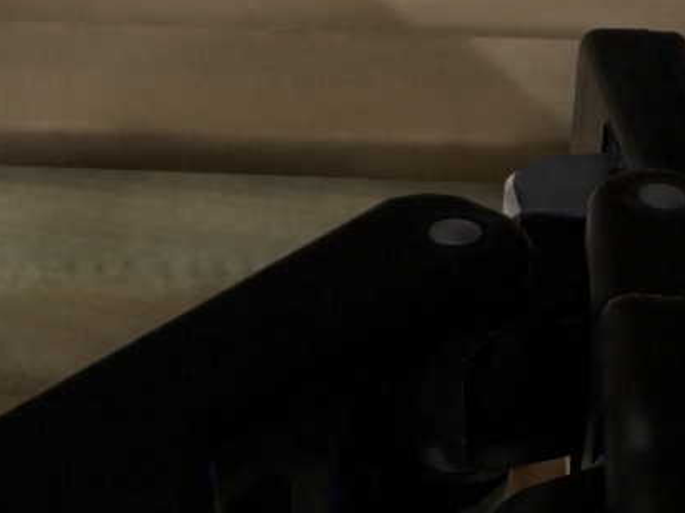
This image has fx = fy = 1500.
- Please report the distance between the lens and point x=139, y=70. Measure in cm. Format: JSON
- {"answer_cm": 19.1}
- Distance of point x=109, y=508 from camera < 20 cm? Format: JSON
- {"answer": true}
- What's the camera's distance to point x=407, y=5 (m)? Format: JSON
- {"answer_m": 0.210}
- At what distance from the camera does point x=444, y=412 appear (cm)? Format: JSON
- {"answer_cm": 12.3}
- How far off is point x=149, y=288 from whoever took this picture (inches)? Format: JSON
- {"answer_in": 6.4}
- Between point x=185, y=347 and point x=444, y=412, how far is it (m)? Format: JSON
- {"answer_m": 0.027}
